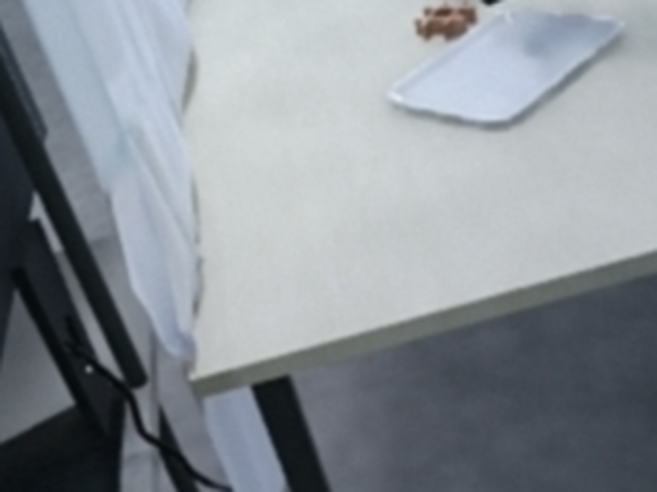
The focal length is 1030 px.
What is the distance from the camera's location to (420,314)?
0.944 metres

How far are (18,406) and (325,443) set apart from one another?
3.286ft

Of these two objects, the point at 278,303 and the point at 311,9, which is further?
the point at 311,9

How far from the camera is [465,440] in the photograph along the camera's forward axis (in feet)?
6.026

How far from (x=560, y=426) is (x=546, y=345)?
0.695ft

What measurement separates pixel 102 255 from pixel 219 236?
14.4cm

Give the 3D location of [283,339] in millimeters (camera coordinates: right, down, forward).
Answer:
(-42, 87, 962)

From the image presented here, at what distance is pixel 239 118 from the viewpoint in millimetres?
1372

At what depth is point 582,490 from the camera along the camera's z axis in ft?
5.551

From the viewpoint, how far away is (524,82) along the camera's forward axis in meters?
1.246

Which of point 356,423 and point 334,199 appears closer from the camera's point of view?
point 334,199

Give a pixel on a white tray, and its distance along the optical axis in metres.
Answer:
[476, 79], 1.281 metres

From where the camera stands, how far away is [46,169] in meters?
0.823

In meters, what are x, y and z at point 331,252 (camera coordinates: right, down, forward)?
(0.002, 0.007, 1.059)

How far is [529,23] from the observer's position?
4.515 feet

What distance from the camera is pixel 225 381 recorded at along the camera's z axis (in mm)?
952

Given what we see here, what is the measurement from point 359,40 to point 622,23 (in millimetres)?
369
